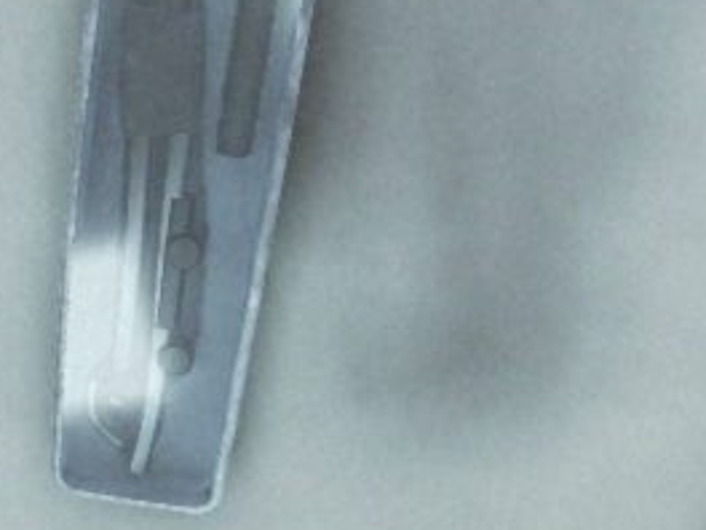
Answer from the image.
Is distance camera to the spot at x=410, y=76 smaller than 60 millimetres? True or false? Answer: False.
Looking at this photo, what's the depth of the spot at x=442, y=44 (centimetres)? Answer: About 13.8 centimetres.
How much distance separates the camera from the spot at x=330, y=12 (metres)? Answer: About 0.133 metres.
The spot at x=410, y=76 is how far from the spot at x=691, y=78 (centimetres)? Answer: About 6.9 centimetres.
